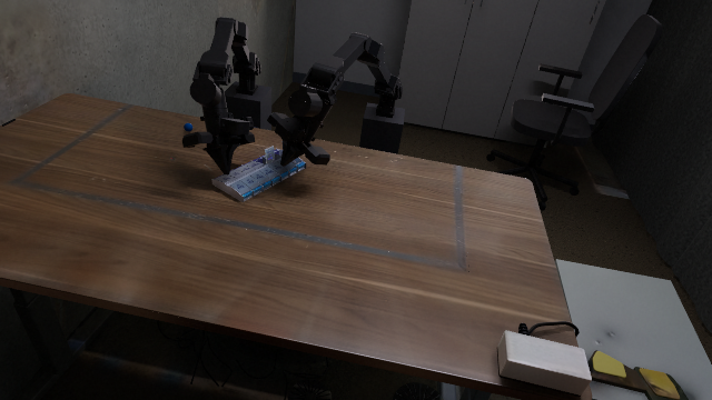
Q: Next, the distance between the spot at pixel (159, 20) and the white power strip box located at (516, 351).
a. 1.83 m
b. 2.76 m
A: a. 1.83 m
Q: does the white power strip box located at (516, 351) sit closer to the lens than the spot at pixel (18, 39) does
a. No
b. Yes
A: b. Yes
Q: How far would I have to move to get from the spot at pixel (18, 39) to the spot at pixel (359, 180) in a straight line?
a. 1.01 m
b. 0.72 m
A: a. 1.01 m
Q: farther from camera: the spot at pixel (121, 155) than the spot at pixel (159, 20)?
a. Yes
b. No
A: b. No
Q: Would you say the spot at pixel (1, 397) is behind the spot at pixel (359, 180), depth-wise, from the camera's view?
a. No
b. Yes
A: b. Yes
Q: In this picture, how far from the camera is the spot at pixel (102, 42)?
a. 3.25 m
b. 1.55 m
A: b. 1.55 m
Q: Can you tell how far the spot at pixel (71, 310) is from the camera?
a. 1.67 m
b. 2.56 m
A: a. 1.67 m
